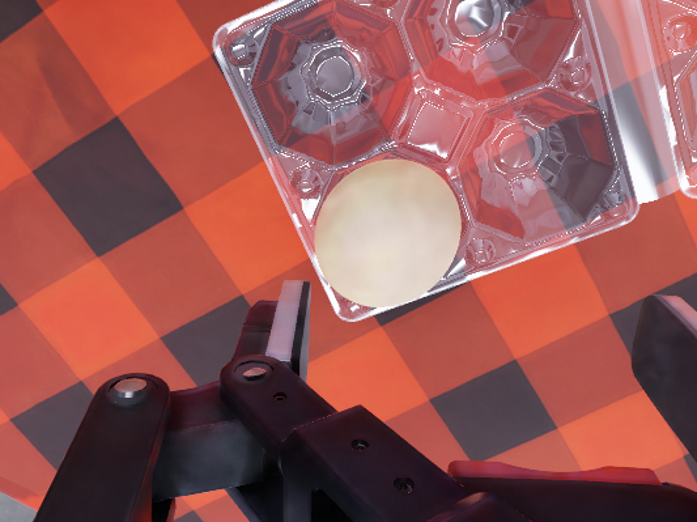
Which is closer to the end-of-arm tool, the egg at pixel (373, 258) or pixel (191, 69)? The egg at pixel (373, 258).
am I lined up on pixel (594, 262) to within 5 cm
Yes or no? No.
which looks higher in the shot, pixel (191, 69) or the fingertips Pixel (191, 69).
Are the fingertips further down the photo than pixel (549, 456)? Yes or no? No.
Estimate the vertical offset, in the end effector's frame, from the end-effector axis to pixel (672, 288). 3.4 cm down.
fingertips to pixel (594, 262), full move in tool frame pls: 6.5 cm to the right, then 2.4 cm down, then 8.4 cm forward.
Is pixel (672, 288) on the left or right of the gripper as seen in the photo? Right.
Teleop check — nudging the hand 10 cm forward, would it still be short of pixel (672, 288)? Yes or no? No.
